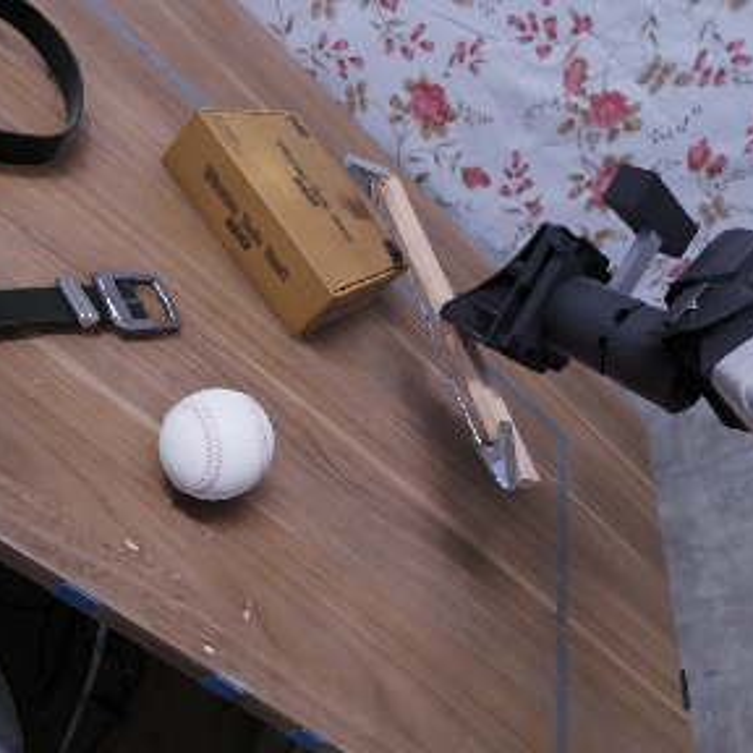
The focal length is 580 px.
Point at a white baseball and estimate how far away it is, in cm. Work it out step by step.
Position in the image: (197, 461)
Edges: (159, 444), (273, 444)
Span in pixels = 273 - 159 = 114 px
Actual span ~ 6.8 cm
Depth = focal length * actual span / span in pixels = 580 * 6.8 / 114 = 34.6 cm
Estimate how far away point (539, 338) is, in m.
0.43
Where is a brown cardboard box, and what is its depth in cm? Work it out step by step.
Position in the image: (270, 181)
Edges: (206, 107), (355, 308)
Span in pixels = sqrt((355 - 206)**2 + (308 - 107)**2) = 250 px
Actual span ~ 21.5 cm
Depth = focal length * actual span / span in pixels = 580 * 21.5 / 250 = 49.9 cm
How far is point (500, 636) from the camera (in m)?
0.52
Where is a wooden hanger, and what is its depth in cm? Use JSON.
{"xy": [495, 419], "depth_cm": 44.5}
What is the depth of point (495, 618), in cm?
52.3
